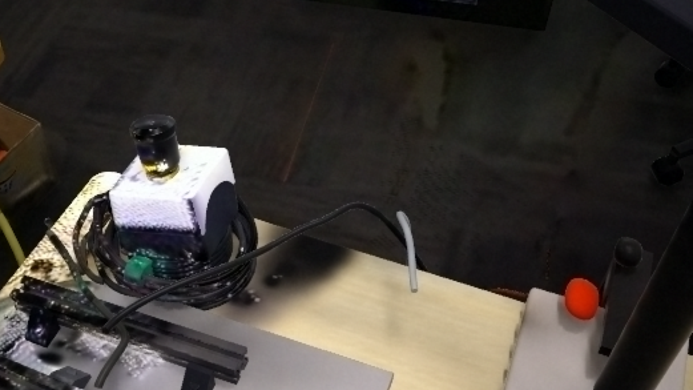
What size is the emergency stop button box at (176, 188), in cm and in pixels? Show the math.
True span ≈ 9.8 cm
Edges: (117, 182), (235, 194)
Span in pixels = √((235 − 117)² + (194 − 182)²) = 119 px
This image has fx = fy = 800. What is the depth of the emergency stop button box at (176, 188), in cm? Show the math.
Distance from the camera = focal length × true span / span in pixels = 800 × 9.8 / 119 = 65.9 cm
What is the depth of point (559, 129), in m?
2.00
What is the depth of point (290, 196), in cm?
189.3
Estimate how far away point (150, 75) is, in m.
2.21
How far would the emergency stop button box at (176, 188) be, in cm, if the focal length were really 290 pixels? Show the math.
Distance from the camera = focal length × true span / span in pixels = 290 × 9.8 / 119 = 23.9 cm
